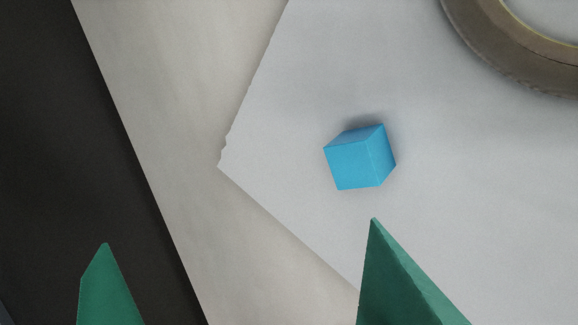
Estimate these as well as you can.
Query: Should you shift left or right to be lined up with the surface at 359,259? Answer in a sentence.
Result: The side of the gripper that the surface at 359,259 is on is the right.
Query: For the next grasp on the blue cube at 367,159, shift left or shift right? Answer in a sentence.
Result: The lateral correction needed for the blue cube at 367,159 is to the right.
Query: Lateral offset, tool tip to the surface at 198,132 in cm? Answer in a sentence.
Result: Centering the tool tip on the surface at 198,132 calls for a sideways translation of 5.8 cm to the left.
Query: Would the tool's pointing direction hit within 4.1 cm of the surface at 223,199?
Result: No
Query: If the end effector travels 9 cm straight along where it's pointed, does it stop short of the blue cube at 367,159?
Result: No
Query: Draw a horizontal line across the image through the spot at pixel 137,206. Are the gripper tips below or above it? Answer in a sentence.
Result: In the image, the gripper tips are below the spot at pixel 137,206.
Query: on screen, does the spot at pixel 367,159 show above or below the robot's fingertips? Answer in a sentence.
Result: The spot at pixel 367,159 appears above the robot's fingertips in the image.
